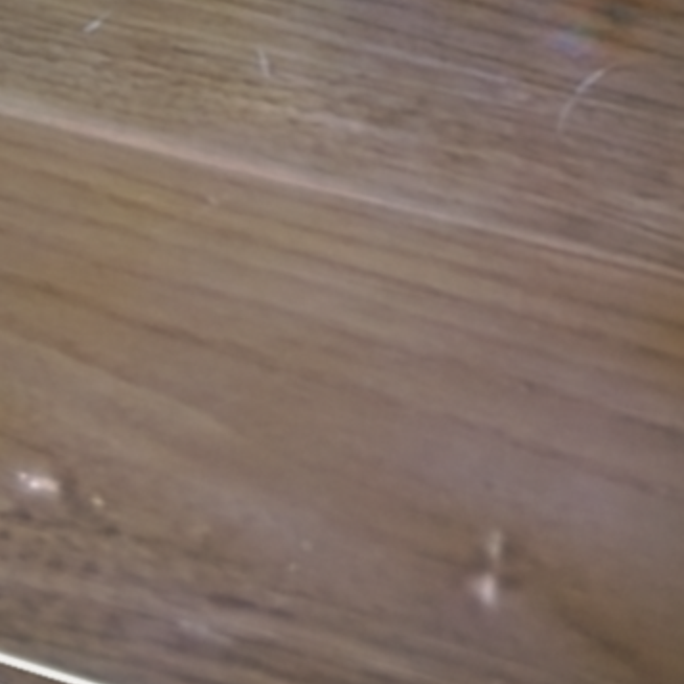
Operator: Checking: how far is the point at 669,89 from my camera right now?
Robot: It's roughly 22.8 centimeters from the lens.
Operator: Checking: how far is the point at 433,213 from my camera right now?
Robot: It's roughly 21.9 centimeters from the lens.
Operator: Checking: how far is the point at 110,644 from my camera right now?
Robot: It's roughly 19.1 centimeters from the lens.
